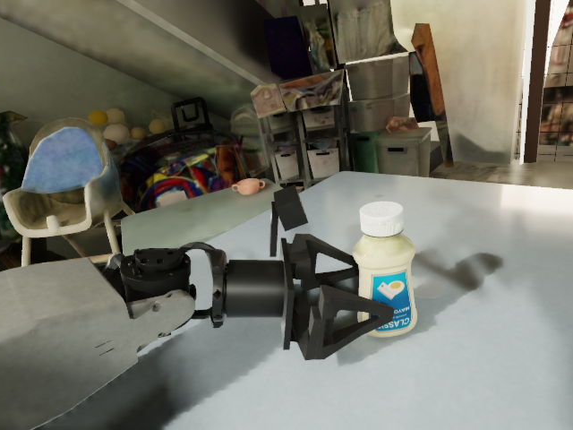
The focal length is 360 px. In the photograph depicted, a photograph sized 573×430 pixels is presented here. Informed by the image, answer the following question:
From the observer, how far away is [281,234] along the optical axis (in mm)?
639

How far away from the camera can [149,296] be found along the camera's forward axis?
12.73 inches

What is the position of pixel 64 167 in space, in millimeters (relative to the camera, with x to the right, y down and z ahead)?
(-965, -205, 1620)

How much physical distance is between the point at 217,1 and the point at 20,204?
1255 millimetres

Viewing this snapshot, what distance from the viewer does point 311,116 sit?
2.020 metres

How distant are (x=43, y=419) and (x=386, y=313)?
279 millimetres

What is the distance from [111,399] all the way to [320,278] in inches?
9.46

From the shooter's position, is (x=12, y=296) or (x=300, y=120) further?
(x=300, y=120)

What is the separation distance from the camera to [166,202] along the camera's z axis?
196.0 centimetres

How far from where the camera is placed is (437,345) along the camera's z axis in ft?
1.131

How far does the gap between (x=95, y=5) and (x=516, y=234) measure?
178.6cm

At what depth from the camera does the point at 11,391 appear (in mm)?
249

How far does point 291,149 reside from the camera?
7.463 feet

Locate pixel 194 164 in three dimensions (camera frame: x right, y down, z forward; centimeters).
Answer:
(-50.2, -27.9, 200.8)

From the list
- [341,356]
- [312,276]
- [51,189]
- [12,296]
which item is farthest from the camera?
[51,189]

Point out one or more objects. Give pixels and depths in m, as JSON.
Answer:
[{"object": "pink cup", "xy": [253, 184], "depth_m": 1.695}, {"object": "high chair", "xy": [54, 182], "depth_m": 1.596}]

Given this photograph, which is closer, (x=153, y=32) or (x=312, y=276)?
(x=312, y=276)

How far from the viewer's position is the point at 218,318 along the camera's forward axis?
34.2cm
